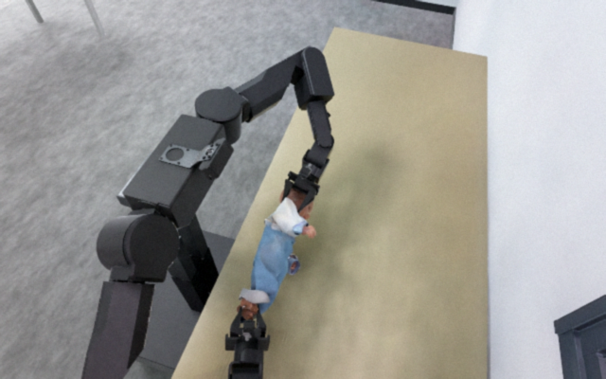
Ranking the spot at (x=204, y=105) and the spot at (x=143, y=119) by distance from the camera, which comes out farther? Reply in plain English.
Of the spot at (x=204, y=105) and the spot at (x=143, y=119), the more remote from the camera is the spot at (x=143, y=119).
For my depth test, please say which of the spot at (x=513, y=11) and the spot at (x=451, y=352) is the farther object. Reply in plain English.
Checking the spot at (x=513, y=11) against the spot at (x=451, y=352), the farther from the camera turns out to be the spot at (x=513, y=11).
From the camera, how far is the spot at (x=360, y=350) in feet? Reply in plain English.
The z-distance from the camera to the spot at (x=360, y=350) is 3.3 feet.
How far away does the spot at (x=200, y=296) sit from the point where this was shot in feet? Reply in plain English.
Judging by eye, the spot at (x=200, y=296) is 4.5 feet from the camera.
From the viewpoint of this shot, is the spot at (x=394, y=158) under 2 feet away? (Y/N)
N.
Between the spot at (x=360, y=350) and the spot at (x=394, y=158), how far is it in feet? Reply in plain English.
The straight-line distance between the spot at (x=394, y=158) and the spot at (x=360, y=350) is 2.5 feet.
